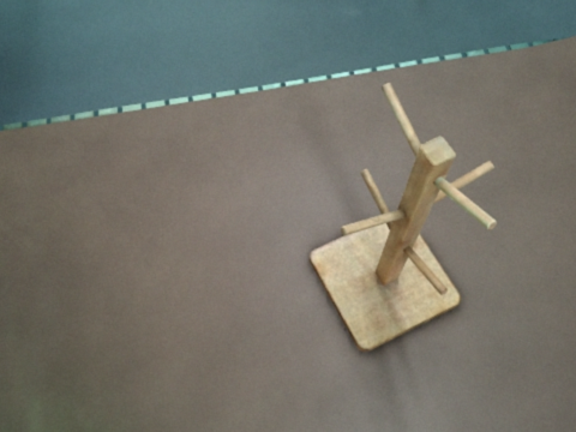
Prompt: Need the camera-distance difference: the surface at (529, 113) minus the wooden mug tree near (379, 288).
Response: 14.5 cm

Prompt: How much distance separates the camera from the surface at (156, 270)?
Response: 86.8 cm

Prompt: Depth to the surface at (221, 286), please.
Response: 85.7 cm

Prompt: Say whether the surface at (232, 343) sits closer to the lens than the surface at (220, 108) does.
Response: yes

Prompt: How far does the surface at (193, 233) lie from the point of view of this shot?
Response: 89.4 cm

Prompt: Let me check the distance from the surface at (523, 144) to the wooden mug tree near (379, 288).
Response: 34.7 cm

Prompt: How far back from the lens is the surface at (523, 144)?
Response: 95.9 cm

Prompt: If you measured straight from the surface at (529, 113) to the surface at (156, 270) with a ruler, what would you get?
Response: 64.6 cm

